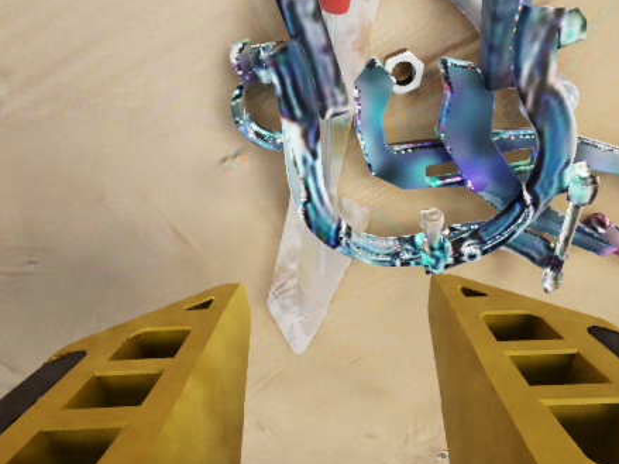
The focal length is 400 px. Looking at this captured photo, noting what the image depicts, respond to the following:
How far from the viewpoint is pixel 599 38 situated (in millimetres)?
134

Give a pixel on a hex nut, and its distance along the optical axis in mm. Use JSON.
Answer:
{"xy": [412, 79], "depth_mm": 140}

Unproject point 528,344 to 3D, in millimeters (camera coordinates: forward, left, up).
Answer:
(61, -34, -17)

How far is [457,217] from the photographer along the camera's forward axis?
186mm

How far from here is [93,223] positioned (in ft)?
0.627

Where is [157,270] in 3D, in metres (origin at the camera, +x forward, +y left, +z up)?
(0.209, 0.076, -0.018)

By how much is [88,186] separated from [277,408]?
0.632 ft

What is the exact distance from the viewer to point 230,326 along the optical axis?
0.085 m

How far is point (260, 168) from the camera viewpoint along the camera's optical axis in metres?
0.172

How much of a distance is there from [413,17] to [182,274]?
16.0 centimetres

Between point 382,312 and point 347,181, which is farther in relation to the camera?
point 382,312

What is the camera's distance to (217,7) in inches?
5.24

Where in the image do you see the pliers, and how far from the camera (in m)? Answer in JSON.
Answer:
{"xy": [484, 176], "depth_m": 0.149}

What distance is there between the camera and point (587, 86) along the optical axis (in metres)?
0.145

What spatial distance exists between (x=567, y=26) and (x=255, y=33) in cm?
10.1

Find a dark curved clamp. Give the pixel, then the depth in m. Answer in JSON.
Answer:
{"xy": [521, 58], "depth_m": 0.113}

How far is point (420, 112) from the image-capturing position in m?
0.154

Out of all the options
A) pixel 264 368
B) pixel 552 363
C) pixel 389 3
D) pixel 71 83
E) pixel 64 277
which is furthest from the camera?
pixel 264 368

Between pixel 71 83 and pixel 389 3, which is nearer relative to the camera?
pixel 389 3

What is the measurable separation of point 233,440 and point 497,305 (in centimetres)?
5.8
